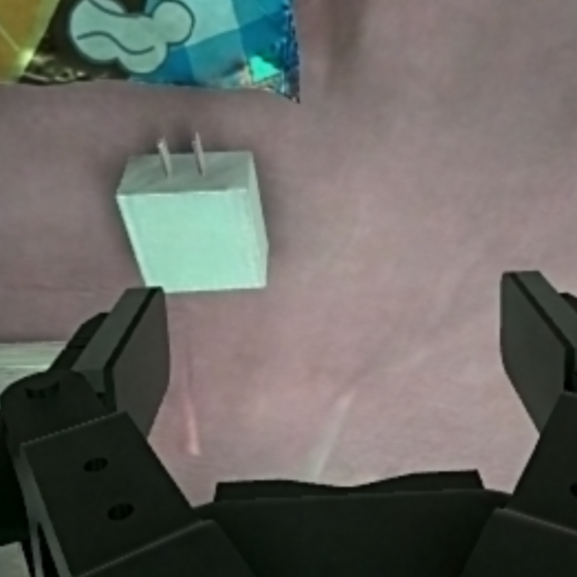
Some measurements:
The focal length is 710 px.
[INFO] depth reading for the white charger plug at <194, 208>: 26 cm.
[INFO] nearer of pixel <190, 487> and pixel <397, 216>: Pixel <397, 216>.
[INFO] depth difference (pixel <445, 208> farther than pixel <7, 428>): 19 cm.
